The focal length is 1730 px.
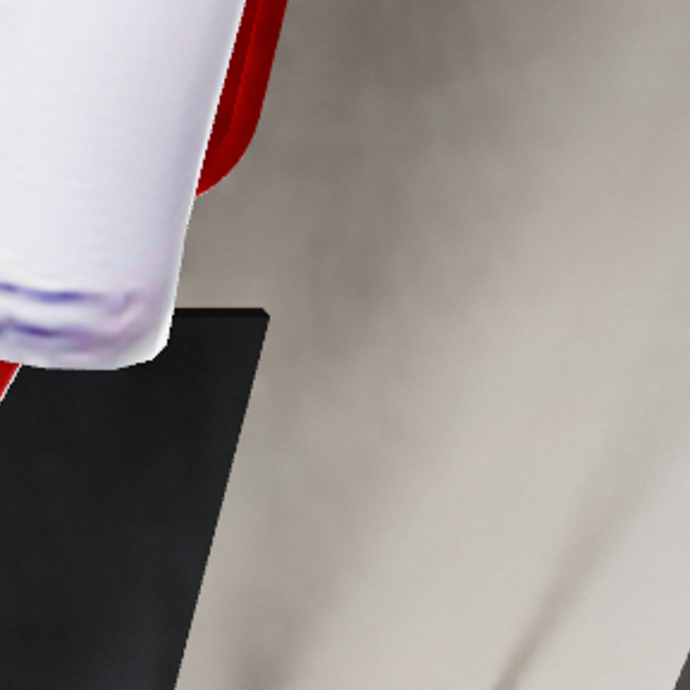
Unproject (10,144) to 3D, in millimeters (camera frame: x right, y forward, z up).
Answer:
(-55, 285, 33)

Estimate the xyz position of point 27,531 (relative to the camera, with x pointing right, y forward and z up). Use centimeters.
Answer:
(-18.1, 99.3, -10.6)

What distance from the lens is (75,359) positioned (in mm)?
309

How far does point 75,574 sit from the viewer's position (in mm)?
1025

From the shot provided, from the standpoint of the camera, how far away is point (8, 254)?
293mm

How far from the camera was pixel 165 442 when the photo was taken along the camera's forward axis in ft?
3.297

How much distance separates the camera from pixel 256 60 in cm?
73.5

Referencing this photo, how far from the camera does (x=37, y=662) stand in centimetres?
104.6

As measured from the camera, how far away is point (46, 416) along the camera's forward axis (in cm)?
95.8

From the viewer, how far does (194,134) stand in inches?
12.37

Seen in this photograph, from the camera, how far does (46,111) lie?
283 millimetres

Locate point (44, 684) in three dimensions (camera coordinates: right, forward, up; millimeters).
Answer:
(-183, 1058, -206)
